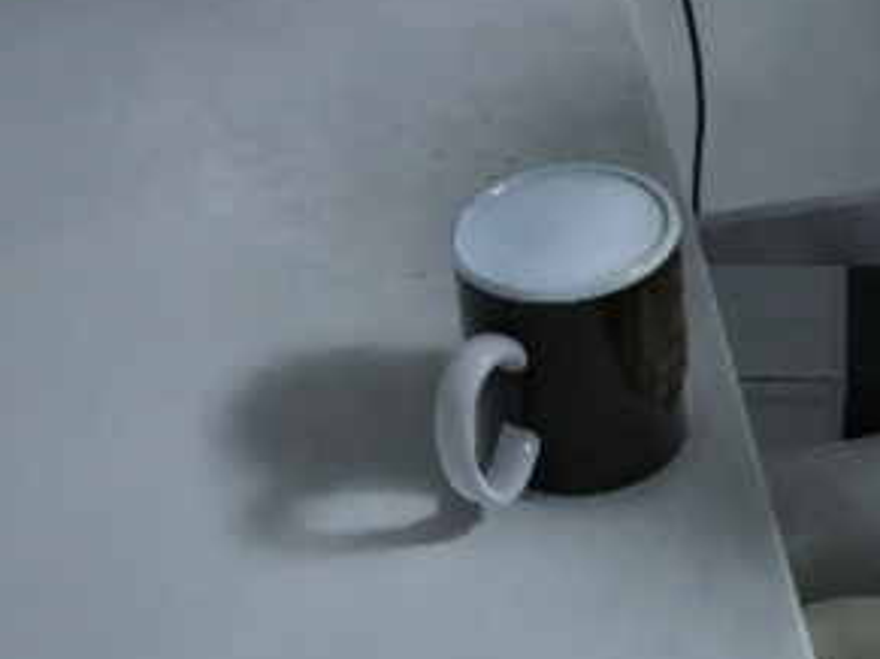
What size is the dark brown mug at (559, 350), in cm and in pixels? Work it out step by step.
True span ≈ 13.0 cm
Opposite edges: (549, 166), (568, 498)
Span in pixels = sqrt((568 - 549)^2 + (498 - 166)^2) = 333 px
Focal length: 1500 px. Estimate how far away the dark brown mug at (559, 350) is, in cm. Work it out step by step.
Distance from the camera = focal length * true span / span in pixels = 1500 * 13.0 / 333 = 58.6 cm
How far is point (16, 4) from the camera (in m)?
1.062
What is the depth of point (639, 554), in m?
0.562
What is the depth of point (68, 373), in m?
0.722
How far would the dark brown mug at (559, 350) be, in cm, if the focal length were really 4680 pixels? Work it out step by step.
Distance from the camera = focal length * true span / span in pixels = 4680 * 13.0 / 333 = 182.7 cm
